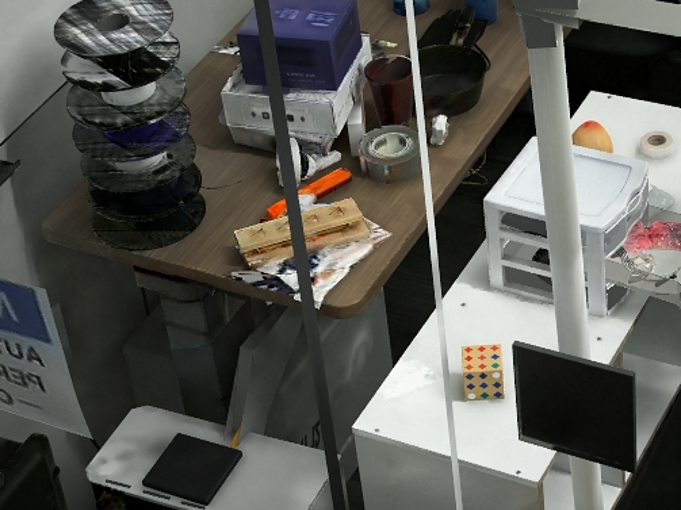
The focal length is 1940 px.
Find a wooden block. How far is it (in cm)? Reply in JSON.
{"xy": [343, 218], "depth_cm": 328.4}
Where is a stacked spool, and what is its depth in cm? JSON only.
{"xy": [118, 37], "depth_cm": 314.6}
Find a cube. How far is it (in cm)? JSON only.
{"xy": [479, 364], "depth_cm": 282.4}
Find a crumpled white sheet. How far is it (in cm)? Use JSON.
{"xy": [333, 264], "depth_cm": 325.7}
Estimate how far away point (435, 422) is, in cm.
282.7
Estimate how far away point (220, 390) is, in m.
3.556
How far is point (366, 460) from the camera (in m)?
2.878
